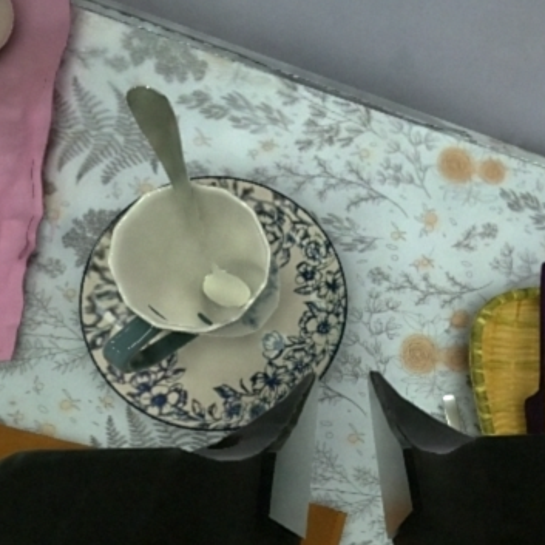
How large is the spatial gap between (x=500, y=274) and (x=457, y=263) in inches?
1.89

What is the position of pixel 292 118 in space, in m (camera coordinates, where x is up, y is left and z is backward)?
(0.143, -0.033, -0.343)

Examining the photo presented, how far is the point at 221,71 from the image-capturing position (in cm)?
36.6

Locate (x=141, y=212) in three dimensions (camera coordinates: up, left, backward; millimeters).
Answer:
(26, 62, -197)

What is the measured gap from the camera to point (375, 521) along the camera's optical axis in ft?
0.71

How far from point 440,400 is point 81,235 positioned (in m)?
0.36

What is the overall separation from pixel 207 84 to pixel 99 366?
0.28m

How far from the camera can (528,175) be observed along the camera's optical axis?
0.955 feet

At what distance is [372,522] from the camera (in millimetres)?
218

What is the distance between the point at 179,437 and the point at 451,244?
0.32m

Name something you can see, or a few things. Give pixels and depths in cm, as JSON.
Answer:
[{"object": "silver spoon", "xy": [158, 133], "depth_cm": 17.4}, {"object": "dark purple knife", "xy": [536, 422], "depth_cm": 19.9}]

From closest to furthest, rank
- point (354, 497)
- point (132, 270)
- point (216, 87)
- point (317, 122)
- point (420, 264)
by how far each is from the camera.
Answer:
point (132, 270)
point (354, 497)
point (420, 264)
point (317, 122)
point (216, 87)

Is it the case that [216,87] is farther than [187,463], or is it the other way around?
[216,87]

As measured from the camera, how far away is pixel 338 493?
23.1 cm

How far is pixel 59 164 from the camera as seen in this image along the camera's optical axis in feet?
1.17

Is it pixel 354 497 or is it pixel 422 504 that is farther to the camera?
pixel 354 497

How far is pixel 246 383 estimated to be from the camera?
26.5 centimetres

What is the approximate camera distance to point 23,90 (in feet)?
1.23
